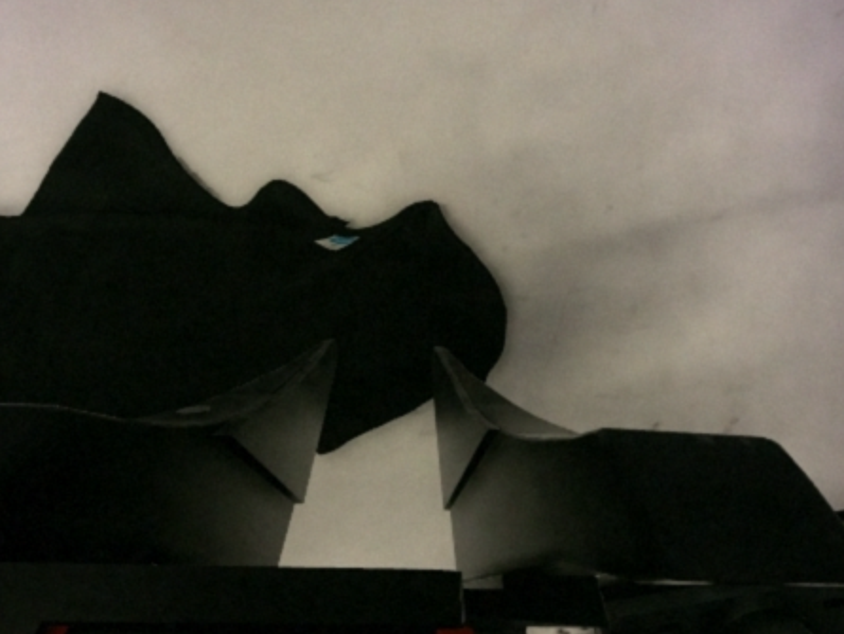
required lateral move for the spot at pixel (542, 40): Right
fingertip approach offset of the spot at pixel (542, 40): 18.2cm
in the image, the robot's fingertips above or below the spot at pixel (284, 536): Above
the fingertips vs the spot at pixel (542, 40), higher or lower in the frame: Lower
